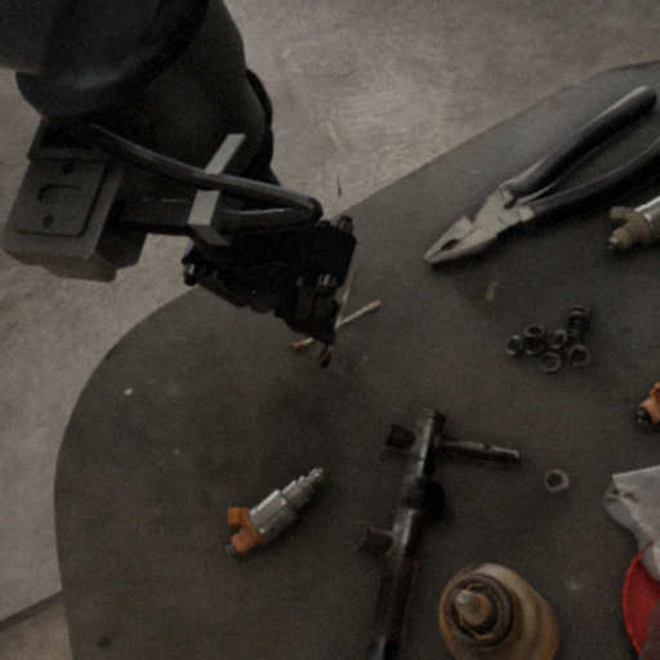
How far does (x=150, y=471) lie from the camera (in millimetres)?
525

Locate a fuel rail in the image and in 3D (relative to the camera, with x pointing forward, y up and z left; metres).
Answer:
(404, 549), at (0.427, -0.127, -0.043)

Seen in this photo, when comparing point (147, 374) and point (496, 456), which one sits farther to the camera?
point (147, 374)

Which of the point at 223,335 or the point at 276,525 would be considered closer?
the point at 276,525

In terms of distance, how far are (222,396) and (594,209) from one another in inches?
11.43

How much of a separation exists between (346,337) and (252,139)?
0.258 meters

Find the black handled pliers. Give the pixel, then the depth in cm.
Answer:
[486,223], 51.1 cm

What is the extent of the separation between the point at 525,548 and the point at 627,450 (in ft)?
0.272

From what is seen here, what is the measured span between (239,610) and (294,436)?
116 mm

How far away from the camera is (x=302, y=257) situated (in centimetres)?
35.0

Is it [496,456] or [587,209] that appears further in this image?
[587,209]

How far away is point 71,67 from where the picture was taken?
0.817 ft

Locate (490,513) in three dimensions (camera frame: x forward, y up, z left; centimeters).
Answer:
(44.0, -11.0, -9.6)

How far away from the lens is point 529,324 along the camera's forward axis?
1.589 feet

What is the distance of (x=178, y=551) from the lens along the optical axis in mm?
492

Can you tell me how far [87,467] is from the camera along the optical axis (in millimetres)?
543

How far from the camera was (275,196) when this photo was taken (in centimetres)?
22.1

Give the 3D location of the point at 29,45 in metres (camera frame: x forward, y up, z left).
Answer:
(0.198, 0.076, 0.081)

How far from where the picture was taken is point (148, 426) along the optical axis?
1.778 feet

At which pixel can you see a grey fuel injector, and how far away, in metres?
(624, 222), 0.479 metres
